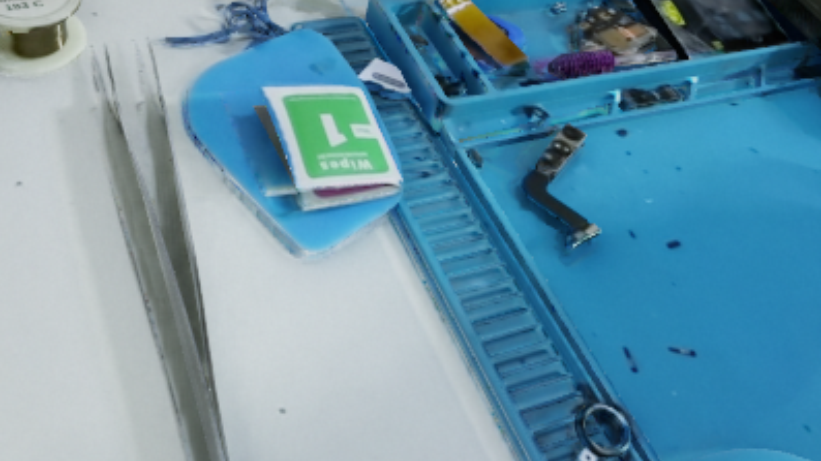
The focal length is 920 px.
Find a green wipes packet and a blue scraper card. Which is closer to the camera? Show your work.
Green wipes packet: at (319, 154), depth ≈ 24.4 cm
Blue scraper card: at (319, 60), depth ≈ 28.3 cm
Depths: 24.4 < 28.3
Closer to the camera: green wipes packet
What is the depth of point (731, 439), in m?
0.219
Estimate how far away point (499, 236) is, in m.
0.250
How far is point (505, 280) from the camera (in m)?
0.240
